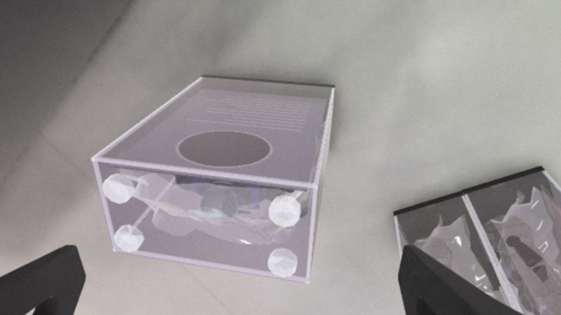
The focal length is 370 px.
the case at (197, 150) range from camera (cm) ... 14
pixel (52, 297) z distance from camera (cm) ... 10
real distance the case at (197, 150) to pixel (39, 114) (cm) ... 13
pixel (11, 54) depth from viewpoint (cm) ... 13
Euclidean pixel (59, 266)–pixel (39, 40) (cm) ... 9
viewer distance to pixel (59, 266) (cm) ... 10
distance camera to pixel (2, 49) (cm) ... 13
